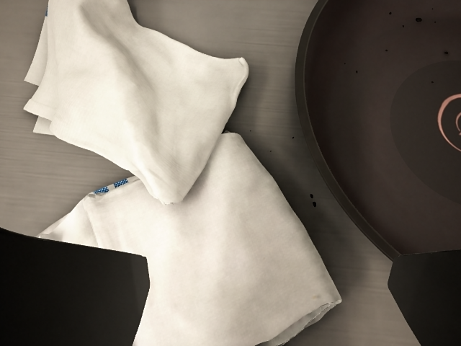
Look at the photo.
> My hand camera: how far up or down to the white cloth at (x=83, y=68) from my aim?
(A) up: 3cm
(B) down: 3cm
(A)
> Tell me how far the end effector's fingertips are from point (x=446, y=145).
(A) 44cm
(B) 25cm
(B)
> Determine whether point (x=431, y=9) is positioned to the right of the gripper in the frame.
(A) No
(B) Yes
(B)
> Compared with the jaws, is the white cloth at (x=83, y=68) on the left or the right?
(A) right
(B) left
(B)
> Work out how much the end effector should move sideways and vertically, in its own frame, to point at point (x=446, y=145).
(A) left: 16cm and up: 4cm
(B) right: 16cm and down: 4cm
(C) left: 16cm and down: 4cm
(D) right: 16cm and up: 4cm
(B)
